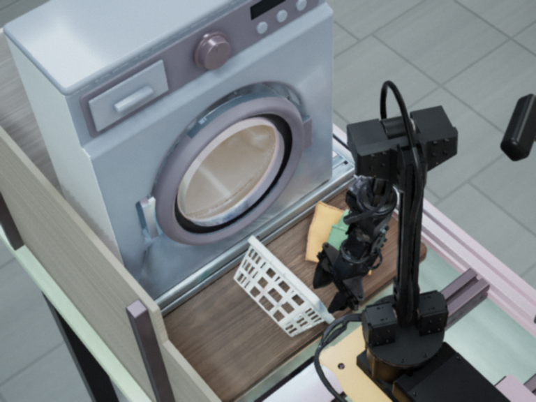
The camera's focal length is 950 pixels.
how long the white plastic basket in real life
[A] 0.570m [B] 0.140m [C] 0.283m [D] 1.151m
[B] 0.140m
Say which is nearer to the lens: the white plastic basket or the washing machine dial.
[A] the washing machine dial [B] the white plastic basket
[A] the washing machine dial
Let me check the distance from the white plastic basket at <290, 318> to the washing machine soap drawer at <133, 92>.
[A] 1.333m [B] 0.410m [C] 0.900m [D] 0.607m
[B] 0.410m
Length of the straight line joining the washing machine door at <232, 138> and the washing machine dial at <219, 52>?
[A] 0.157m [B] 0.279m
[A] 0.157m
What's the minimum gripper opening that fits around the white plastic basket?
[A] 0.068m [B] 0.113m [C] 0.185m
[A] 0.068m
